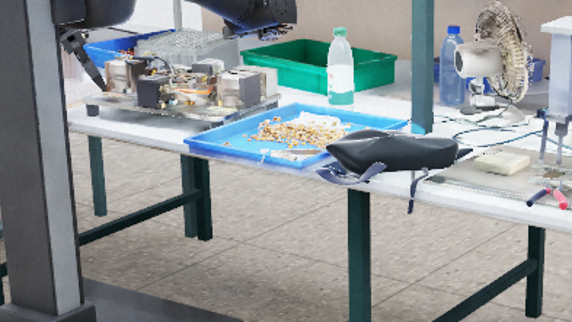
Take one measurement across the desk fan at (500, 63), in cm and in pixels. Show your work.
Real size ≈ 19.7 cm
Endpoints: (454, 63), (532, 64)
Size in pixels = √((532 − 454)² + (64 − 63)²) = 78 px
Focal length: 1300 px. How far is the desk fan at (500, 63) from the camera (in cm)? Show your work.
Depth = focal length × real size ÷ size in pixels = 1300 × 19.7 ÷ 78 = 328.3 cm
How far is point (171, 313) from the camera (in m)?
3.208
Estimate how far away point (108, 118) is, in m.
3.277
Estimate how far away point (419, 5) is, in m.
3.020
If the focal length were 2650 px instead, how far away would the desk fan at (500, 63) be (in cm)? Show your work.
Depth = focal length × real size ÷ size in pixels = 2650 × 19.7 ÷ 78 = 669.3 cm
